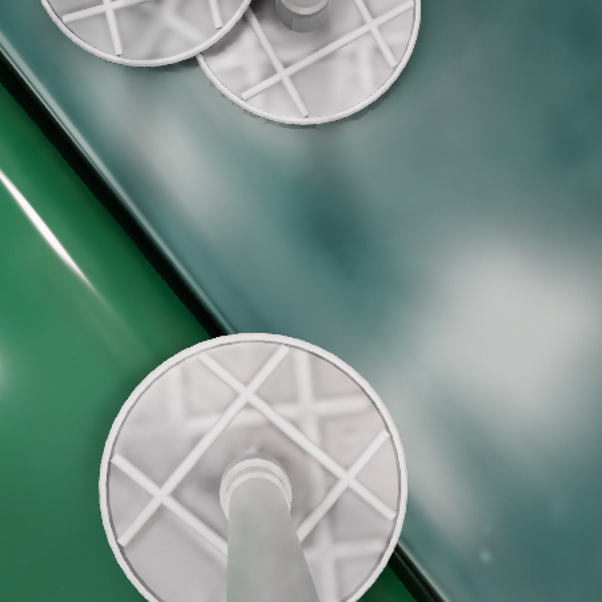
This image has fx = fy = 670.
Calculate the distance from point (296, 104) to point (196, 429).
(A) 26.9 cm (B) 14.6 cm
B
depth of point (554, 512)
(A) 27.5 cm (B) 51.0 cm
A
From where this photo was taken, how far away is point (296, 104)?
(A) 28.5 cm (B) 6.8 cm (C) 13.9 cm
A
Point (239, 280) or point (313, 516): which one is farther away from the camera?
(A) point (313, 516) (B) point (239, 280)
B
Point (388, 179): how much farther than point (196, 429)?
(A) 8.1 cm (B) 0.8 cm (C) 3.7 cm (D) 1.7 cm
A
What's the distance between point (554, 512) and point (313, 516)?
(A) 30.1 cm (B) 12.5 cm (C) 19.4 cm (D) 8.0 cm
B
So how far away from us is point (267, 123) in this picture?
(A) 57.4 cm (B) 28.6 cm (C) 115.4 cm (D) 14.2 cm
B
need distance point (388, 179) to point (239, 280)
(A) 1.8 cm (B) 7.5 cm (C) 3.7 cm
B
